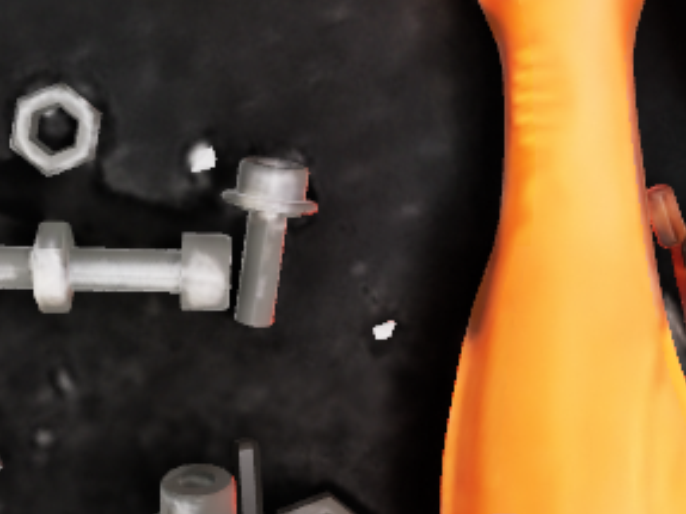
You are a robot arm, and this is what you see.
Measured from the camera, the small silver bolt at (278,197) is 0.158m away.
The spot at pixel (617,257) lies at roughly 0.155m from the camera.
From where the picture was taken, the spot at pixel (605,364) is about 0.152m away.
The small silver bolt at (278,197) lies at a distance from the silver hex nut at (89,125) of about 0.026m.
